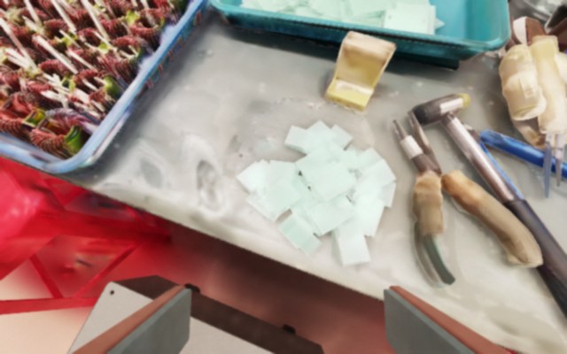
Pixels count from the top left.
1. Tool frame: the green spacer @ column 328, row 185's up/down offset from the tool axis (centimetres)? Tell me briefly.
The green spacer @ column 328, row 185 is 6.2cm up.
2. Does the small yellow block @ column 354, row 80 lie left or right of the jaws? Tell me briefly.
The small yellow block @ column 354, row 80? right.
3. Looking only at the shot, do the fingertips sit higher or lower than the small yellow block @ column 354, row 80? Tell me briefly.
The fingertips are lower in the shot.
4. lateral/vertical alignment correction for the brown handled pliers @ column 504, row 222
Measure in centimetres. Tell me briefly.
Translate 18.5cm right and 2.9cm up.
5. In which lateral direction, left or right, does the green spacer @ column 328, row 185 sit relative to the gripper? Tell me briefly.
It's right for the green spacer @ column 328, row 185.
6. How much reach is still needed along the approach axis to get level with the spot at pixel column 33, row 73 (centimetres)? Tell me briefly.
Something like 10.1cm.
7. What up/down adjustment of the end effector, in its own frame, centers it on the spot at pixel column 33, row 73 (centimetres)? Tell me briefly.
Move 17.8cm up.
